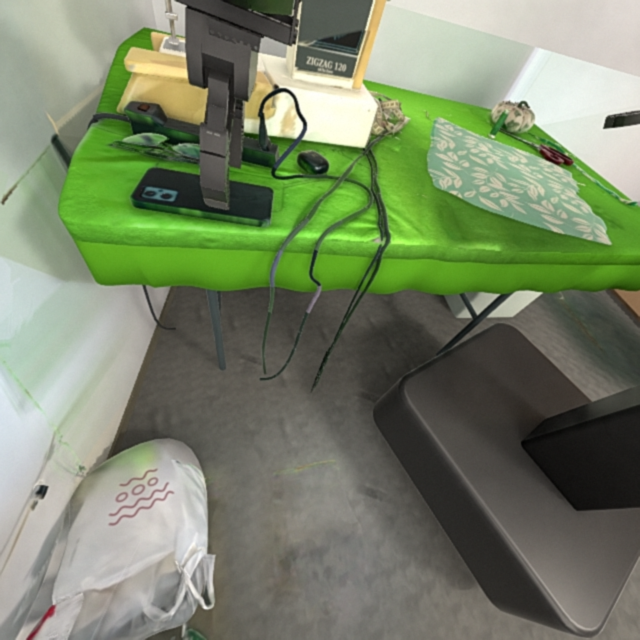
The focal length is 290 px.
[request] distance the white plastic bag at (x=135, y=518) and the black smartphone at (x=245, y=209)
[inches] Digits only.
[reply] 27.6
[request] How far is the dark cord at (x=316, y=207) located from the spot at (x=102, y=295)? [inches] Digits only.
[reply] 23.2
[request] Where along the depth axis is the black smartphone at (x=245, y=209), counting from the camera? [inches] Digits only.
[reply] 15.5
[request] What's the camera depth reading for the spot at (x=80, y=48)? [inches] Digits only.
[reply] 21.4
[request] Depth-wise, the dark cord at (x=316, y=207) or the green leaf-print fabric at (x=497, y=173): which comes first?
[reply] dark cord
